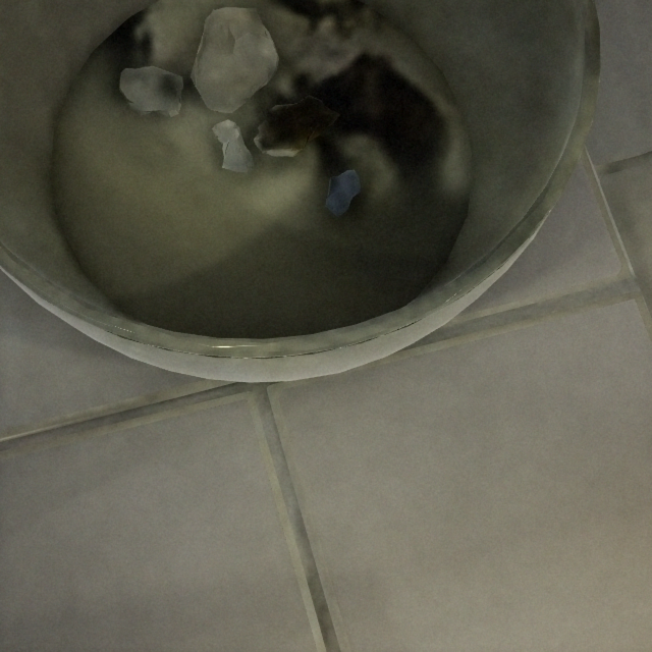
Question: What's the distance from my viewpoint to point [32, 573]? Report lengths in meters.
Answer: It's 0.42 metres away.

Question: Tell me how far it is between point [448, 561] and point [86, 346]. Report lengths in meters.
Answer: It comes to 0.10 metres.

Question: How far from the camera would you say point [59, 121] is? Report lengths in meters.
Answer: I'd estimate 0.45 metres.

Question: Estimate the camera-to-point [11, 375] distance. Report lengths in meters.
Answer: 0.44 metres or so.

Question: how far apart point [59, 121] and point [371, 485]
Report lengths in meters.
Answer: Around 0.11 metres.

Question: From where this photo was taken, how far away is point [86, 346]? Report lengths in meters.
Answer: Approximately 0.44 metres.

